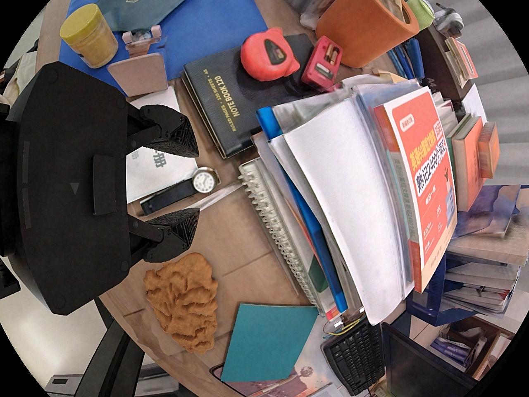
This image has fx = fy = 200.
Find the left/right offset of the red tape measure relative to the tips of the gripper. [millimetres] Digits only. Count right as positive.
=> 62
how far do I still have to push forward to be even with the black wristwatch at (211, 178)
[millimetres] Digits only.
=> 60
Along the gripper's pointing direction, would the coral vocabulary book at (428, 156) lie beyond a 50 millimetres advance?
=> no
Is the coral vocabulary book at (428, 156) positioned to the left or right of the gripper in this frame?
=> right
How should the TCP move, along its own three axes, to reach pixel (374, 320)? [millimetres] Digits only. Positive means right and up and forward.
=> [229, -196, 38]
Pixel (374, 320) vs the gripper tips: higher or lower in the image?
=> lower
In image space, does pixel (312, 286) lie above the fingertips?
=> no
